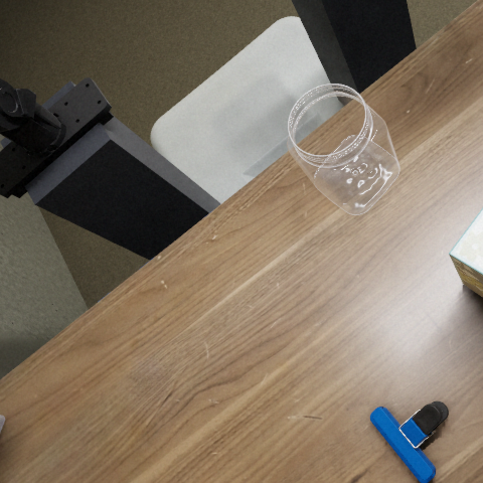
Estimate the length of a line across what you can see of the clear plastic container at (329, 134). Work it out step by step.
True size ~ 9.4 cm
Edge pixels: (308, 178), (376, 113)
Apparent size = sqrt((376 - 308)**2 + (178 - 113)**2) = 94 px
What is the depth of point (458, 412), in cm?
53.6
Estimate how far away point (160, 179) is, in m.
0.891
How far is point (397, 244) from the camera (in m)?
0.604
